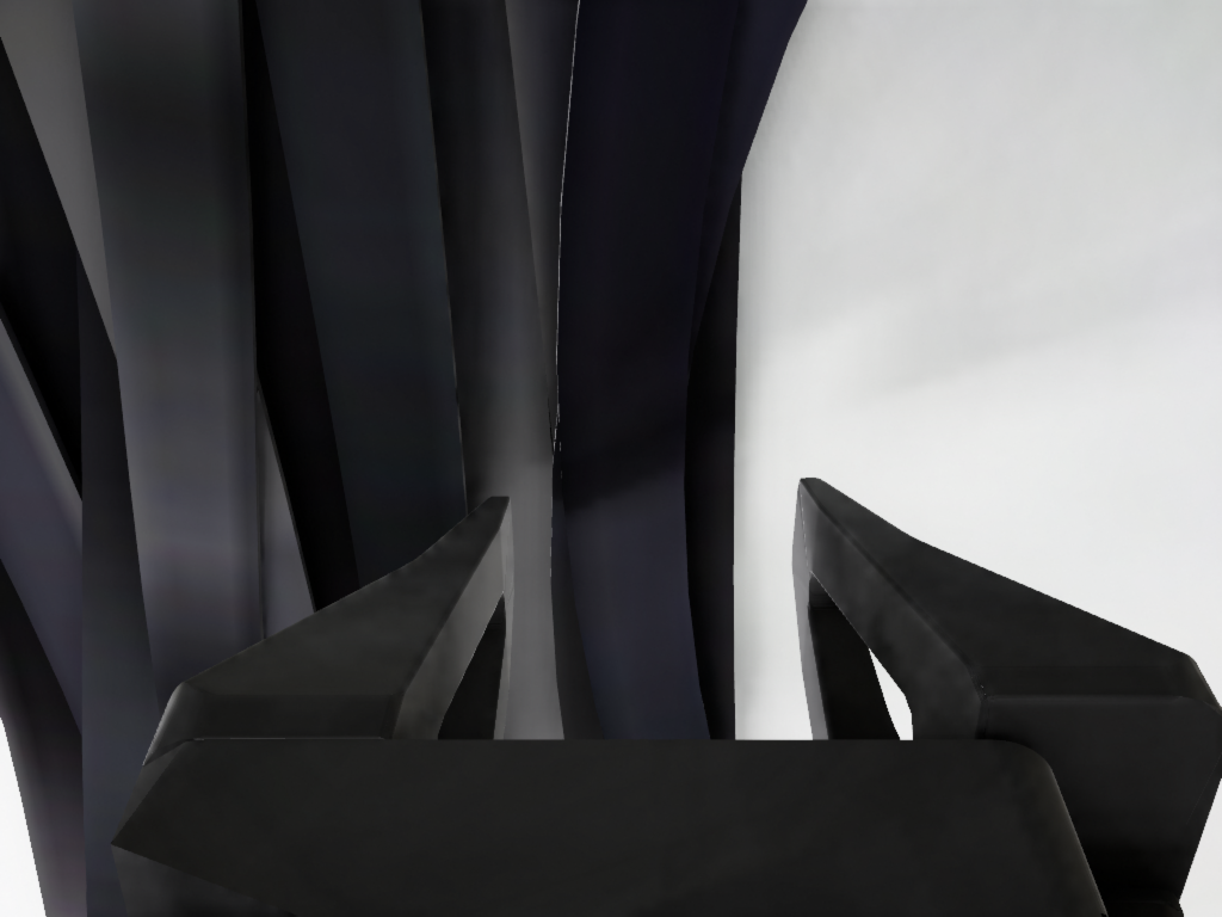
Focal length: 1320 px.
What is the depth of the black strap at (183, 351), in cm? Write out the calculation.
Actual span ≈ 1.8 cm
Opposite edges: (117, 360), (256, 343)
Apparent span = √((256 - 117)² + (360 - 343)²) = 140 px
Distance from the camera = focal length · actual span / apparent span = 1320 · 1.8 / 140 = 17.0 cm
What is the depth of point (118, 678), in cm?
21.5
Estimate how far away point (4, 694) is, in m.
0.227
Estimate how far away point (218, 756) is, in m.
0.100
